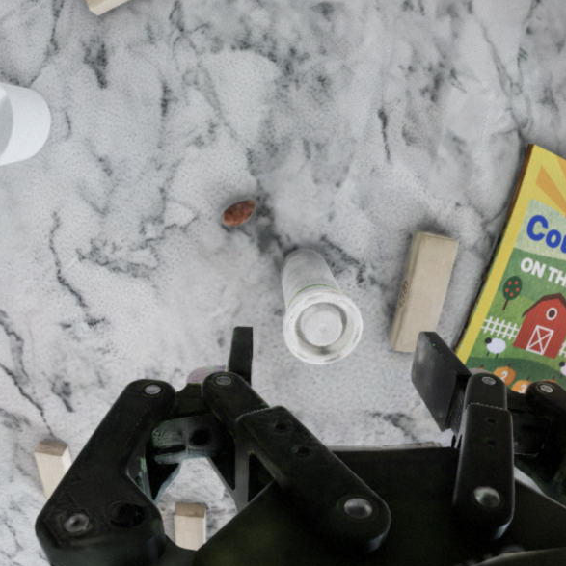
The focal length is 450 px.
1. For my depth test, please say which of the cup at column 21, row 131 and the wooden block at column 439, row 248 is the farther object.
the wooden block
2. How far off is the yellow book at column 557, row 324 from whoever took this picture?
28.1 centimetres
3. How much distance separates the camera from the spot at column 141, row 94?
23.3 centimetres
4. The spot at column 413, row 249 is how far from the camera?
26.4 centimetres
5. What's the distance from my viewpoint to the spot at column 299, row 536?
7.0 centimetres
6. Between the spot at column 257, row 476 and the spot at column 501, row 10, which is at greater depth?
the spot at column 501, row 10
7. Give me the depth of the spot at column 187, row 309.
27.5 centimetres
